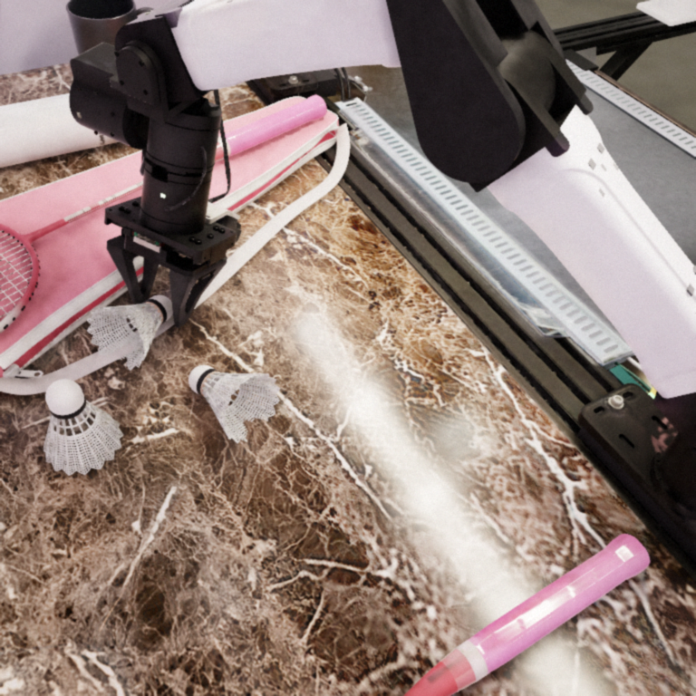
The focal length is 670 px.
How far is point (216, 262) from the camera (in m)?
0.615
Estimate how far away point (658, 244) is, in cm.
41.4
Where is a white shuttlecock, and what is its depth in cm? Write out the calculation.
Position in the image: (159, 314)
Edge pixels: (103, 307), (152, 338)
Apparent size = sqrt((152 - 103)**2 + (338 - 307)**2) = 58 px
True size ~ 5.2 cm
Depth = focal length * true size / apparent size = 670 * 5.2 / 58 = 60.1 cm
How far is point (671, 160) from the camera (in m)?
0.902
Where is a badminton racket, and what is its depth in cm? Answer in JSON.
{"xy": [479, 651], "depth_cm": 44.5}
